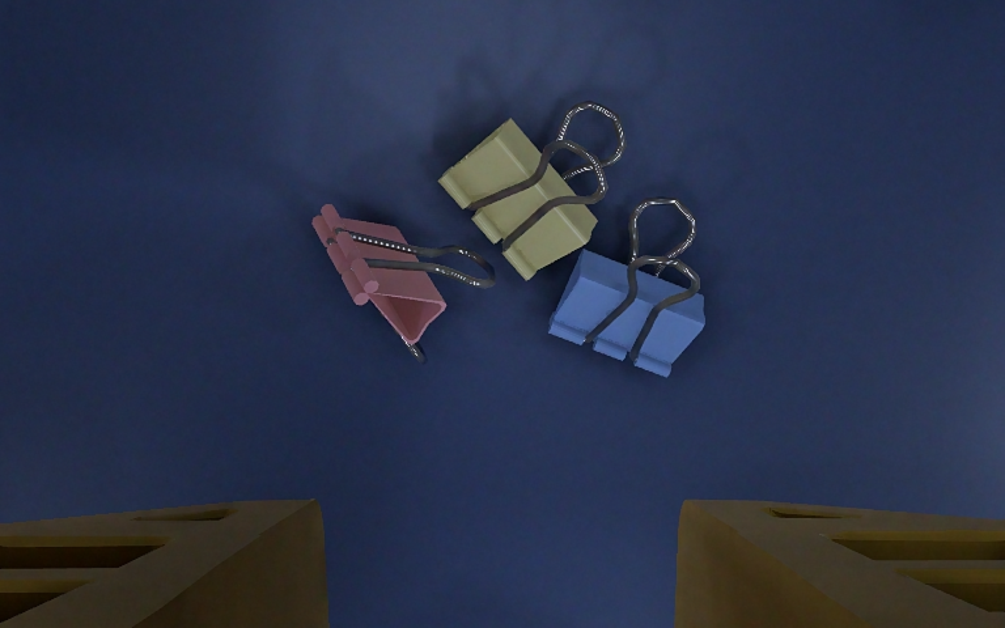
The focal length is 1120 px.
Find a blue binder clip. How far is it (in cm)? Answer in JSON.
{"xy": [623, 318], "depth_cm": 12.1}
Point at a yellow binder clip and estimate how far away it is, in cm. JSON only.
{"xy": [537, 213], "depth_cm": 11.5}
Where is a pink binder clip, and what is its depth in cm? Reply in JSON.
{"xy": [391, 280], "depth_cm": 11.2}
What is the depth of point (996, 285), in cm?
12.6
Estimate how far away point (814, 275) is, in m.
0.126
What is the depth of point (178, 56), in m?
0.118
